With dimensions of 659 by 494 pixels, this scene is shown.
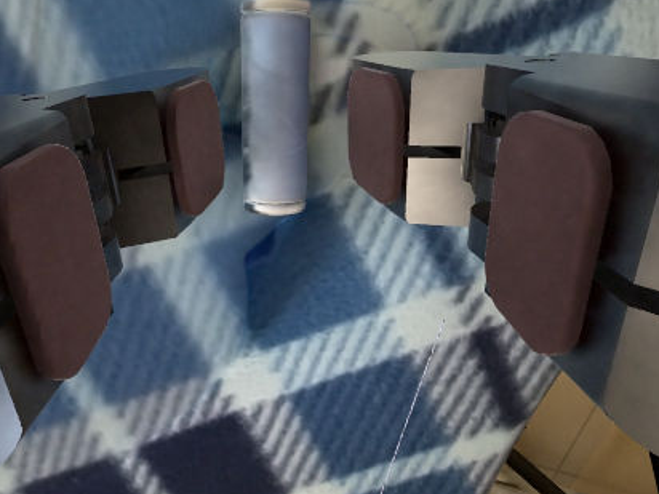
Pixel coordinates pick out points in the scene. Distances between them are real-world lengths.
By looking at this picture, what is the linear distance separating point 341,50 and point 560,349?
0.423 feet

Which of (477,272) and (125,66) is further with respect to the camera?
(477,272)

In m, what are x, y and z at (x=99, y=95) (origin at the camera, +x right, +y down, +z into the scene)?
(-0.046, -0.030, 0.096)

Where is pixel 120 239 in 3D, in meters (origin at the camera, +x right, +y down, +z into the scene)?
(-0.047, -0.002, 0.107)

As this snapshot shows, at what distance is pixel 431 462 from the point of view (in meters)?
0.218

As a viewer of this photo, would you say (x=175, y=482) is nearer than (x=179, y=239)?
No

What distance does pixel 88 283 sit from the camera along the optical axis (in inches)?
2.77

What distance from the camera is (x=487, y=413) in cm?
21.3

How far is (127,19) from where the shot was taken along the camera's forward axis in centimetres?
15.6

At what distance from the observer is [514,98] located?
0.075 m

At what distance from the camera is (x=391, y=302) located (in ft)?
0.639

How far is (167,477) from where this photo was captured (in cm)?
20.8

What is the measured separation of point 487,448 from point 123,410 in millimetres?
151

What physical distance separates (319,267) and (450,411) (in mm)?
83

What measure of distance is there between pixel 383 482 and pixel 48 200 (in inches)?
7.87

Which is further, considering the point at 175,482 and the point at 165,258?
the point at 175,482

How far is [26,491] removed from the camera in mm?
204

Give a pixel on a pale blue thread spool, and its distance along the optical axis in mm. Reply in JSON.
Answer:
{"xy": [274, 82], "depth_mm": 147}
